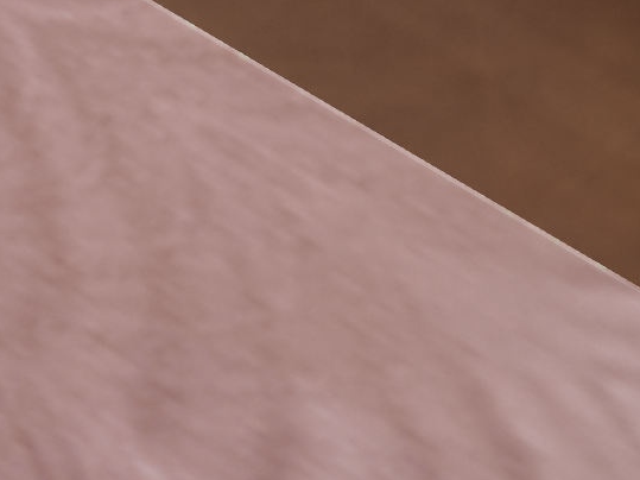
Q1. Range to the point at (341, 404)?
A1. Maybe 42.0 centimeters.

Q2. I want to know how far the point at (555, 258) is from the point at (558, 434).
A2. ~2.6 centimeters

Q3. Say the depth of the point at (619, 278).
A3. Depth: 43.1 centimeters.

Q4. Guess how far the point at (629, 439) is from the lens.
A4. 41.7 centimeters from the camera.

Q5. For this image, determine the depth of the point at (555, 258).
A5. About 43.3 centimeters.

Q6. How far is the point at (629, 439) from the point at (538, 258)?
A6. ~2.8 centimeters

